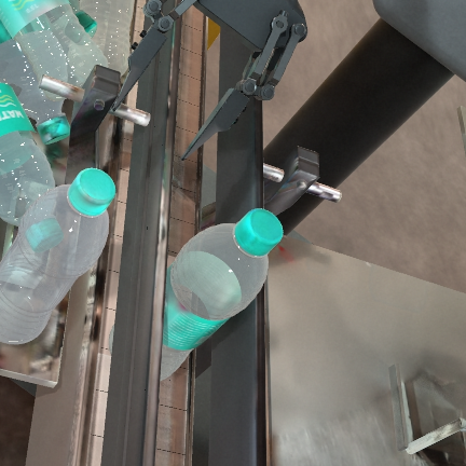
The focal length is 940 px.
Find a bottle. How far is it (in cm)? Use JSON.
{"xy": [223, 284], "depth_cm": 67.3}
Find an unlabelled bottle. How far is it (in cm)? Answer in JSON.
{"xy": [49, 252], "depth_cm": 68.9}
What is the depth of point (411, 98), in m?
1.299
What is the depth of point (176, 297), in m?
0.704
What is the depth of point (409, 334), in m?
1.165
